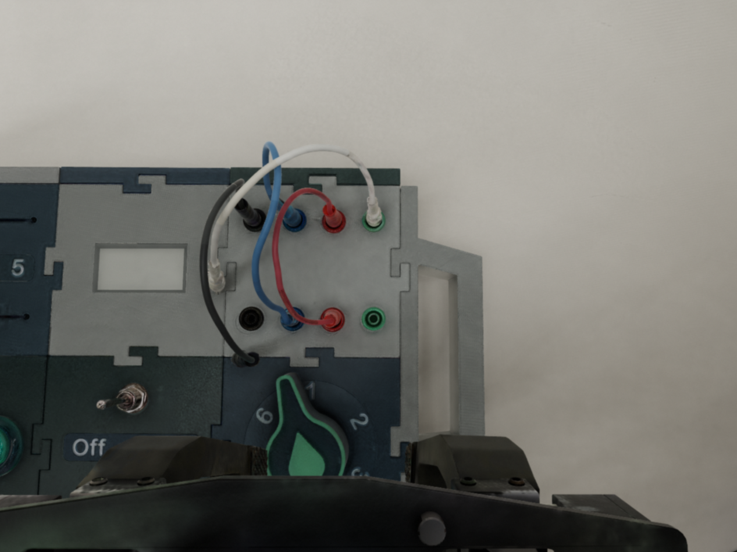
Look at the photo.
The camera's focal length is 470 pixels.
Work out whether the black patch cable at 210,224 or the point at 388,361 is the more distant one. Answer: the point at 388,361
distance from camera to the red patch cable at 279,282? Answer: 190 mm
In terms of distance to the camera, which is greater: the blue patch cable at 274,201 or the point at 445,114? Answer: the point at 445,114
Relative to the camera, is the point at 699,339 farther off than the point at 230,240? Yes or no? Answer: yes
